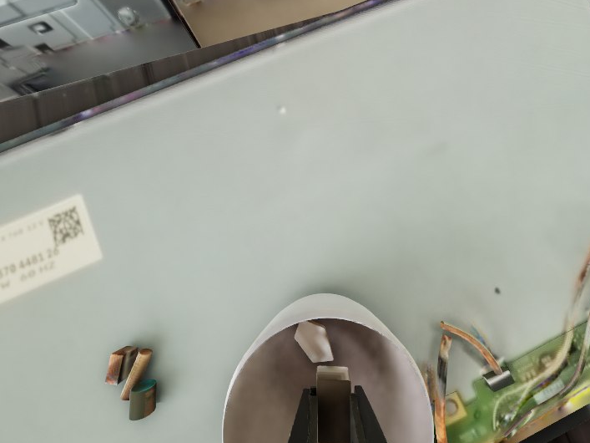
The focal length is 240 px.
Prompt: How far should the end effector advance along its axis to be level with the flat pentagonal block near (x=309, y=337)? In inches, please. Digits only.
Response: 1.6

Prompt: How far forward is the small rectangular block near (x=128, y=357), measured from the fingertips along where the gripper points? In inches, please. Digits only.
Response: 1.6

Prompt: In the direction the gripper is pointing, how far off is the short oval cylinder near (x=147, y=399)? In inches, please. Digits only.
Response: 1.2

Prompt: Gripper needs to go left or right to reach the short oval cylinder near (x=147, y=399)?
Response: left

Prompt: How far would my fingertips travel in a straight line to get to the slender brown cylinder near (x=137, y=378)? In inches, please. Digits only.
Response: 4.9

